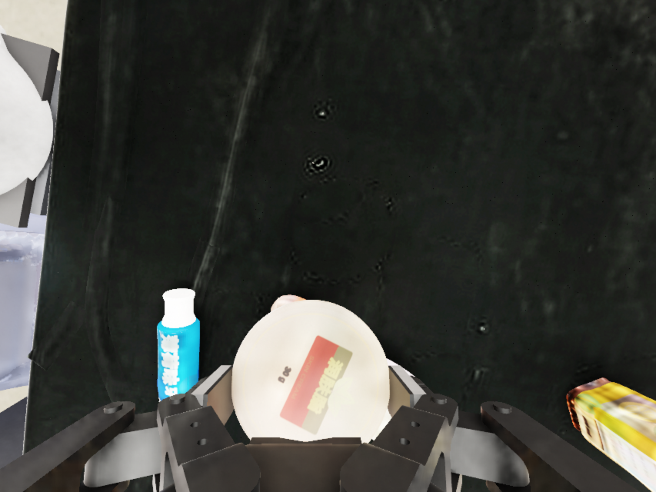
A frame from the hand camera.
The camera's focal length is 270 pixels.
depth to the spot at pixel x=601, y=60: 0.275m.
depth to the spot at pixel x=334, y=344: 0.132m.
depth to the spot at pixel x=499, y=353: 0.295m.
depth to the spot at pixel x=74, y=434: 0.070m.
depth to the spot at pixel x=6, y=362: 0.366m.
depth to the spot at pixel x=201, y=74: 0.248m.
